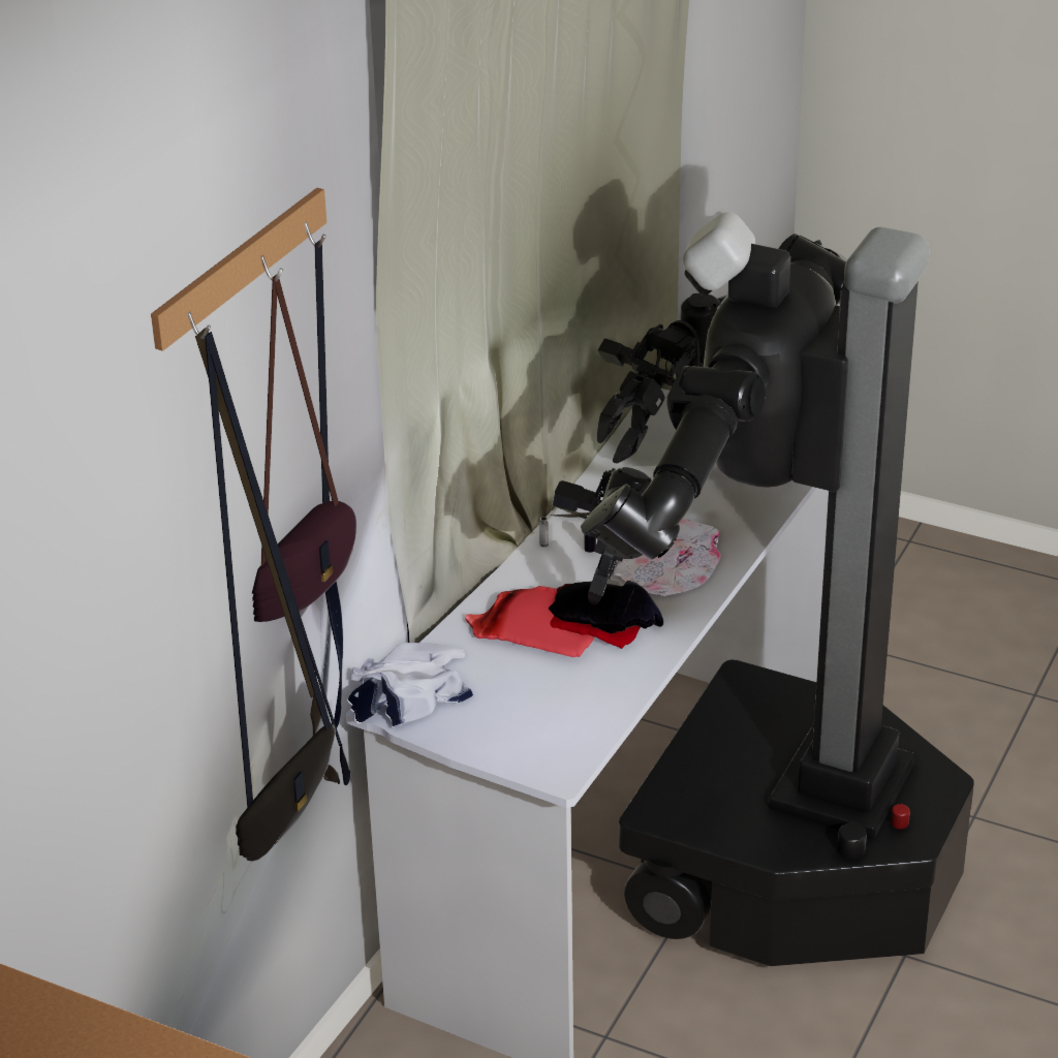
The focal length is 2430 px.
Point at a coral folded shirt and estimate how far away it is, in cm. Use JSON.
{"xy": [514, 621], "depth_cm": 449.2}
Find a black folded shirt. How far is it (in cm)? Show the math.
Pixel: (569, 604)
Endpoints: (548, 607), (658, 607)
Size in the image = 658 - 548 = 110 px
Physical size: about 20.3 cm
Depth = focal length * physical size / size in the image = 2430 * 20.3 / 110 = 448.4 cm
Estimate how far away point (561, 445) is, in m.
4.850
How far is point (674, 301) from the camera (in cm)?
522.1
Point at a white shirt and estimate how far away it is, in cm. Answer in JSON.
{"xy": [410, 694], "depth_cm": 432.0}
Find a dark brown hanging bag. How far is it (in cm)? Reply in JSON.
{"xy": [276, 819], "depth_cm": 404.4}
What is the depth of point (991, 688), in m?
5.512
